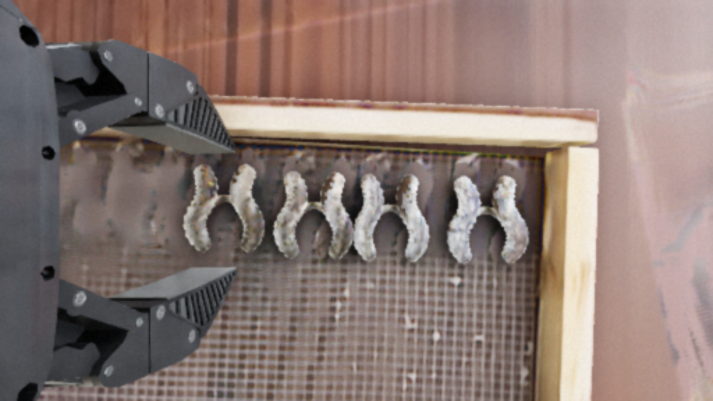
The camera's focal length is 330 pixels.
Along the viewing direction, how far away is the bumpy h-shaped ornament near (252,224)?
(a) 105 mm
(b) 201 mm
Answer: b
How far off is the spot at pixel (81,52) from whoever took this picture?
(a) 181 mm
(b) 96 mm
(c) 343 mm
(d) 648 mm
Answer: b
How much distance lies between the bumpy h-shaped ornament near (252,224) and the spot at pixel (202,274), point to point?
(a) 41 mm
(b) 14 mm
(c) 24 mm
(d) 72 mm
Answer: a
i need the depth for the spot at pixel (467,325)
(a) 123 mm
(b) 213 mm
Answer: b
